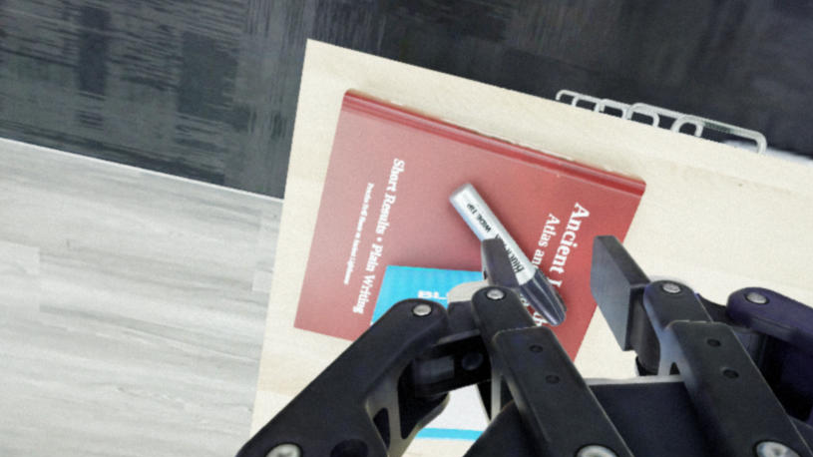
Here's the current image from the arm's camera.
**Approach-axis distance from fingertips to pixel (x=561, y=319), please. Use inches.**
7.7 in

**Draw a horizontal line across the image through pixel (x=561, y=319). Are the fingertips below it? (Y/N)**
N

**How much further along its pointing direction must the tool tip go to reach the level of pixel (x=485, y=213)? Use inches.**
7.9 in

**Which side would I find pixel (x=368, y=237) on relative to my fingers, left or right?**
Left

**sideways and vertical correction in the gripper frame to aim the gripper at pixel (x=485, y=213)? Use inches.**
Left by 0.2 in, down by 2.1 in

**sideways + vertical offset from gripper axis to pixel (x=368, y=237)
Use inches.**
Left by 3.8 in, down by 3.1 in

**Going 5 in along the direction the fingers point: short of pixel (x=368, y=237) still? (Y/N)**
Y

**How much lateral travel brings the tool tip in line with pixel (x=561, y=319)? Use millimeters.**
Right by 58 mm

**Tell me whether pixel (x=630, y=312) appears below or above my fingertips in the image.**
Below

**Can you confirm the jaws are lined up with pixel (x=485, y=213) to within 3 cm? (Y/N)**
N

